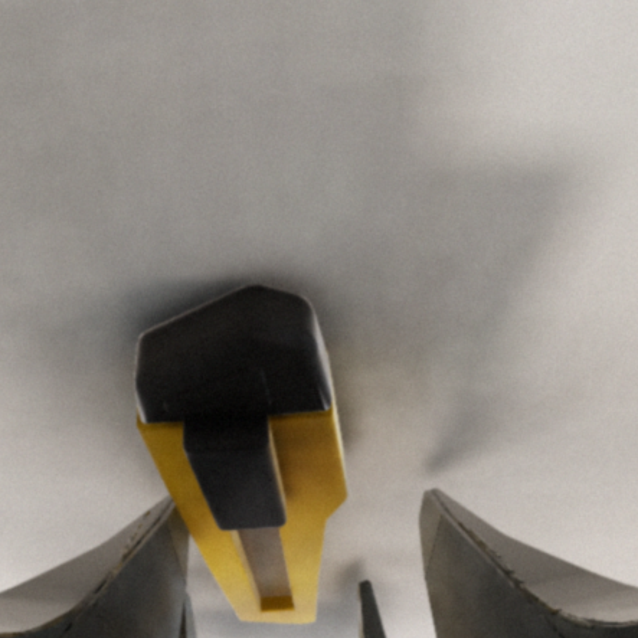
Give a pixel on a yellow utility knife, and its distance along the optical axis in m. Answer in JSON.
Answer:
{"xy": [246, 514], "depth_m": 0.123}

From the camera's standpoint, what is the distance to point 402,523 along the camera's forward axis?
0.181 meters

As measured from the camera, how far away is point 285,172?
8.6 centimetres

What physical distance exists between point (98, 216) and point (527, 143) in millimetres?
53

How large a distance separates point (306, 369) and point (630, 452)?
0.101 meters

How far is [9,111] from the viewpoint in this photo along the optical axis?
0.245 ft

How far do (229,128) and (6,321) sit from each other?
0.158ft

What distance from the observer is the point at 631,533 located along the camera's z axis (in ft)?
0.711

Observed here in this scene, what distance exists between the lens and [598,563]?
0.240 meters

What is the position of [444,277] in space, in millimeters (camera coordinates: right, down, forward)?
(18, -6, 105)

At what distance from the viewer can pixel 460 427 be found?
142mm

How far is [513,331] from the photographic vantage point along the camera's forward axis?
117 millimetres

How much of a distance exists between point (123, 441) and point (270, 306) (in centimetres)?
5.4

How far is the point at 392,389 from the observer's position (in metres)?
0.128

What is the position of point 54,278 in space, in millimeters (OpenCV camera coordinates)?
(-36, -5, 97)
